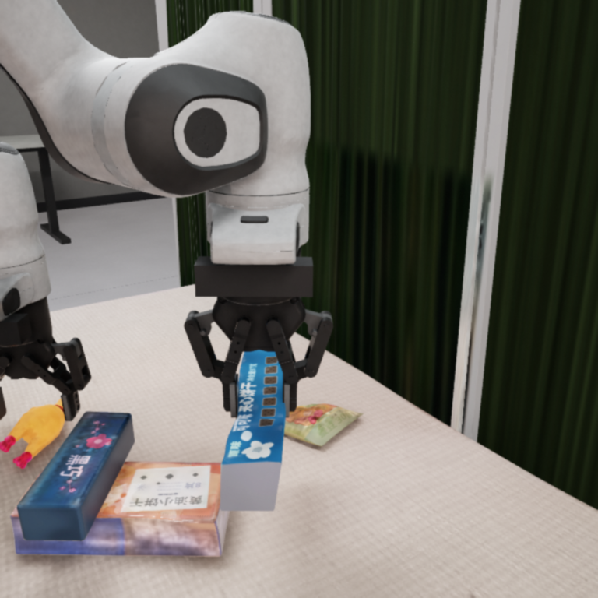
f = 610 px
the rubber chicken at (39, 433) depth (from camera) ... 74.2 centimetres
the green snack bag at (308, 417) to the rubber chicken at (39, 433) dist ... 33.0 centimetres
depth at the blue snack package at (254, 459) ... 48.1 centimetres
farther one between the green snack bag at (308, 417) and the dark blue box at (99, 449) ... The green snack bag
